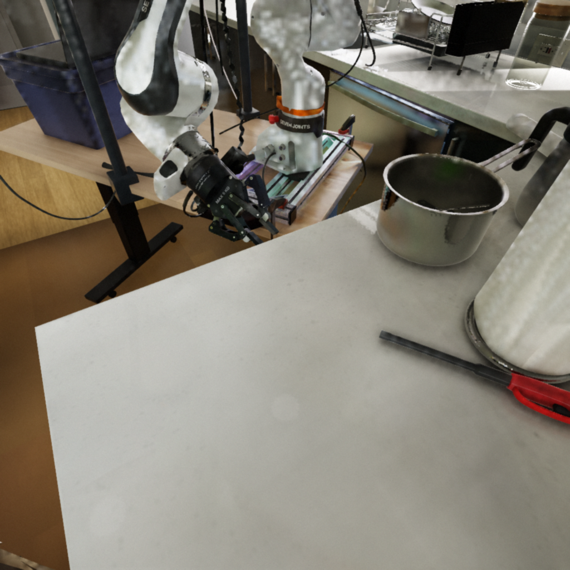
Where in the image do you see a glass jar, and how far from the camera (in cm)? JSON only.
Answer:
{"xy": [529, 66], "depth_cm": 107.3}

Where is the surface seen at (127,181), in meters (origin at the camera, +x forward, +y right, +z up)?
(1.006, -0.451, 0.296)

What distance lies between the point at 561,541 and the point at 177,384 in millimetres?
382

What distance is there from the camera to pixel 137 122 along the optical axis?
0.606 meters

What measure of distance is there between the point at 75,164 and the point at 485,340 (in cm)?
120.0

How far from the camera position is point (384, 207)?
530 mm

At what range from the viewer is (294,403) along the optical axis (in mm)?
381

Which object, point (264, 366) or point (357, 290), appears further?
point (357, 290)

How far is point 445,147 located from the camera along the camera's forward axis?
43.82 inches

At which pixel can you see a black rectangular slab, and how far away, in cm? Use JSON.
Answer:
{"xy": [481, 35], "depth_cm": 114.6}

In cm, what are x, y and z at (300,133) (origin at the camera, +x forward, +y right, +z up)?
(93.8, 4.2, 40.2)

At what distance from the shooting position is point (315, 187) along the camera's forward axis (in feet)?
3.292

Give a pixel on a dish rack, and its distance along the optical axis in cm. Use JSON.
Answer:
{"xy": [434, 37], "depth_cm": 126.1}

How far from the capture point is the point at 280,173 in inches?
39.85

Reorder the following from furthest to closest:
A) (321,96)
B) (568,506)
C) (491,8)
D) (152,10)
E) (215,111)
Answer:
(215,111), (491,8), (321,96), (152,10), (568,506)

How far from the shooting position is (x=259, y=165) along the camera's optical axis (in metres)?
1.085

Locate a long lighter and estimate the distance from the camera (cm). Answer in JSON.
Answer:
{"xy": [534, 393], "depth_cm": 37.1}

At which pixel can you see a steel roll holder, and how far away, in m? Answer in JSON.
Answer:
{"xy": [555, 378], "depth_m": 0.391}

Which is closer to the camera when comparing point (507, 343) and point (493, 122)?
point (507, 343)

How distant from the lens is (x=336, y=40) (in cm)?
80.2

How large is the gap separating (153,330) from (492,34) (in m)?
1.430

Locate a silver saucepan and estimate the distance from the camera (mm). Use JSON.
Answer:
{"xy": [453, 181], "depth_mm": 579}
